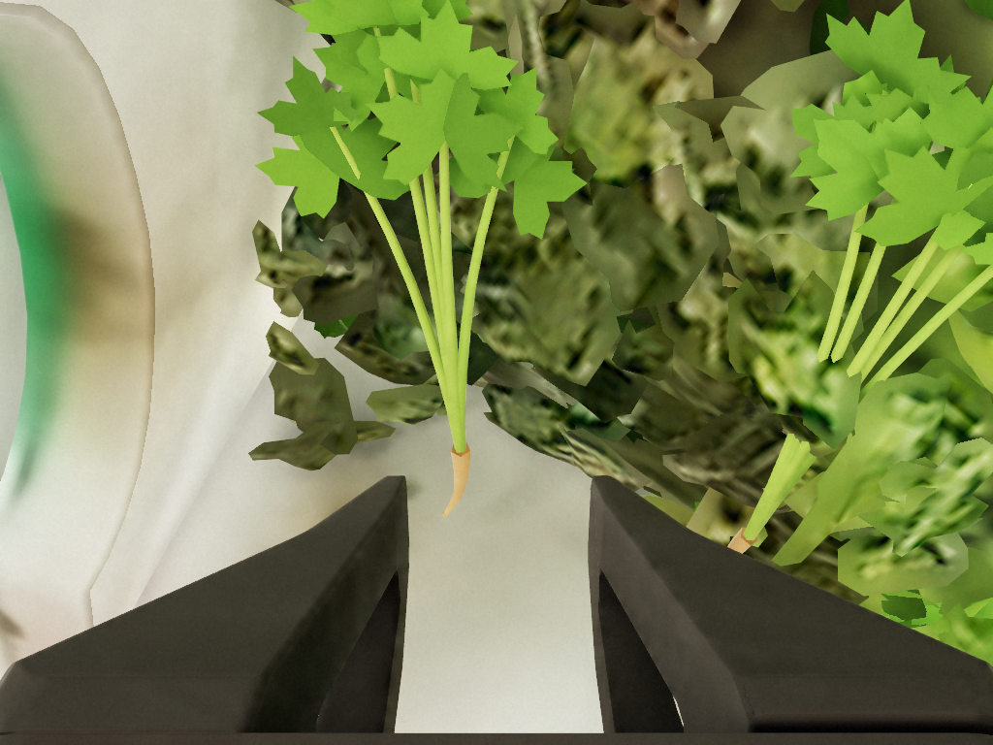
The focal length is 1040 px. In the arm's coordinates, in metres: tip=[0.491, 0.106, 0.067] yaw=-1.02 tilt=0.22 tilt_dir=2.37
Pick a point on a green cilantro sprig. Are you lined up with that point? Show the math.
Green cilantro sprig: pixel (450, 85)
Spot straight below the gripper: (570, 310)
Error right in the picture ≈ -0.015 m
Error up in the picture ≈ 0.052 m
Picture right, in the arm's axes = (cos(yaw), sin(yaw)) = (cos(-1.02), sin(-1.02)) = (0.523, -0.852)
Picture up, in the arm's axes = (-sin(yaw), cos(yaw)) = (0.852, 0.523)
Move = error right · picture right + error up · picture up = -0.015 · (0.523, -0.852) + 0.052 · (0.852, 0.523) = (0.036, 0.040) m
New position = tip + move = (0.491, 0.106) + (0.036, 0.040) = (0.527, 0.146) m
Distance to move = √(0.036² + 0.040²) = 0.054 m
Lined up (within 0.02 m)? 0.054 ≥ 0.02, so no
